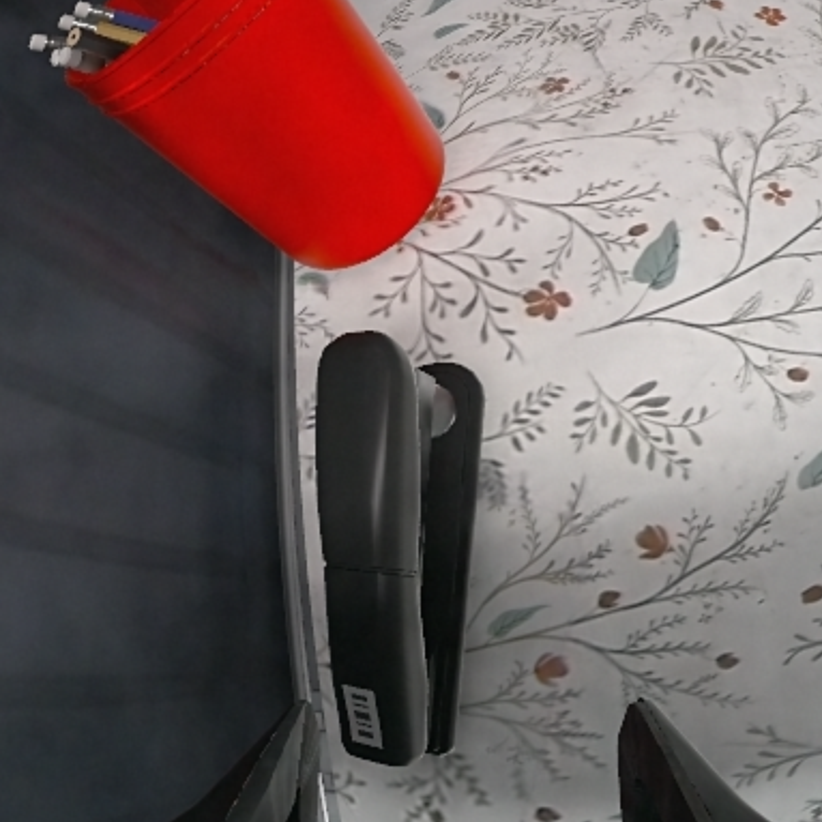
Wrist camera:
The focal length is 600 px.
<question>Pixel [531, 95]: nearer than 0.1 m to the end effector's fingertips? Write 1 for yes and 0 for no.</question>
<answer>0</answer>
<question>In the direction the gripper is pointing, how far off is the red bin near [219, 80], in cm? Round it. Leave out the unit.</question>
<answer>13</answer>
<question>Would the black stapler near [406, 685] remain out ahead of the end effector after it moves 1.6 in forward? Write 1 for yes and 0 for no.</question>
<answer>1</answer>
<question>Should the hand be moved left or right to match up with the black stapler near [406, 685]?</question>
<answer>left</answer>
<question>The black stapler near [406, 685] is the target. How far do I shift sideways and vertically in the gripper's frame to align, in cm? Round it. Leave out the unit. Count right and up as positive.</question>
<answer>(-2, -6)</answer>
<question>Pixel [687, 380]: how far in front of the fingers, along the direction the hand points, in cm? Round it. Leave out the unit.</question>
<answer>13</answer>
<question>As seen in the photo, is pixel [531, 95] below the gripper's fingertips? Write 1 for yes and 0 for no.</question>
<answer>0</answer>
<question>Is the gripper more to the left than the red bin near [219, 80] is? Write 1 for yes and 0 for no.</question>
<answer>0</answer>
